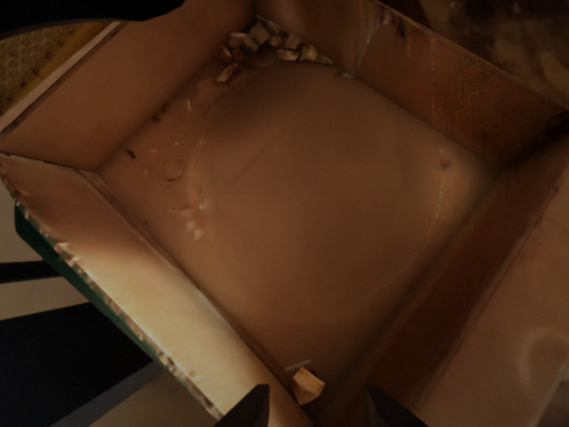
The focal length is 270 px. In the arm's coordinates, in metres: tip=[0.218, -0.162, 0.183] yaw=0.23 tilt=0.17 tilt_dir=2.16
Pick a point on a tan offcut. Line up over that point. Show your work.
Tan offcut: pixel (303, 386)
Going straight down, the gripper lands at: (320, 325)
Gap right in the picture ~ -0.011 m
Gap up in the picture ~ -0.033 m
Picture right, in the arm's axes = (cos(yaw), sin(yaw)) = (cos(0.23), sin(0.23)) = (0.974, 0.228)
Picture up, in the arm's axes = (-sin(yaw), cos(yaw)) = (-0.228, 0.974)
Move = gap right * picture right + gap up * picture up = -0.011 * (0.974, 0.228) + (-0.033) * (-0.228, 0.974) = (-0.003, -0.035) m
Goal = tip + move = (0.218, -0.162) + (-0.003, -0.035) = (0.215, -0.197) m
Length of the move = sqrt((-0.003)**2 + (-0.035)**2) = 0.035 m
Lined up already (within 0.02 m)? 0.035 >= 0.02, so no
